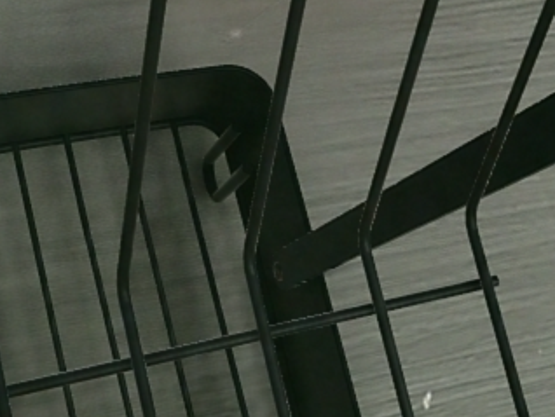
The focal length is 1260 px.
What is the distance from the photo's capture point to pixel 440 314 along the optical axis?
17.47 inches

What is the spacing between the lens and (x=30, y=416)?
1.297ft

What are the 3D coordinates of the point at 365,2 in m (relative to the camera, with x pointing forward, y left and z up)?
(0.465, -0.033, 0.077)

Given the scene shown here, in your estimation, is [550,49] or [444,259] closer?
[444,259]

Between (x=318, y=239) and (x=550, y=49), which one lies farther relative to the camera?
(x=550, y=49)

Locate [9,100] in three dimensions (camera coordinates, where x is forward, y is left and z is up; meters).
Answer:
(0.346, 0.073, 0.029)

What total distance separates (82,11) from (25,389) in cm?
24.8

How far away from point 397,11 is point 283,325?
10.59 inches

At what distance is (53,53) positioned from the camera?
425 millimetres

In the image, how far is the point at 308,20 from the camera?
456mm

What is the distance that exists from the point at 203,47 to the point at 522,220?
133mm

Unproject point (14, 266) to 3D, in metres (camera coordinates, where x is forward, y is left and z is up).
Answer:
(0.405, 0.083, -0.018)

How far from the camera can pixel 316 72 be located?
0.45m

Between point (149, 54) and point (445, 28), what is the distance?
31.4 centimetres

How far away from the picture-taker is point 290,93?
0.45 metres

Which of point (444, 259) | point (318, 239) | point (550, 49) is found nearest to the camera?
point (318, 239)

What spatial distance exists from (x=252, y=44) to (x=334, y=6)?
36mm

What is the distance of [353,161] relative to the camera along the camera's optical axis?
44.8cm

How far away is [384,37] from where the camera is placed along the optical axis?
0.46 meters

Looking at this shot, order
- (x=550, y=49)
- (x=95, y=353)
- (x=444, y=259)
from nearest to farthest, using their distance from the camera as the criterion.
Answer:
1. (x=95, y=353)
2. (x=444, y=259)
3. (x=550, y=49)

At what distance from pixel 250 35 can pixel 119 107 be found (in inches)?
3.33

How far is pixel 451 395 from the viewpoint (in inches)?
17.23
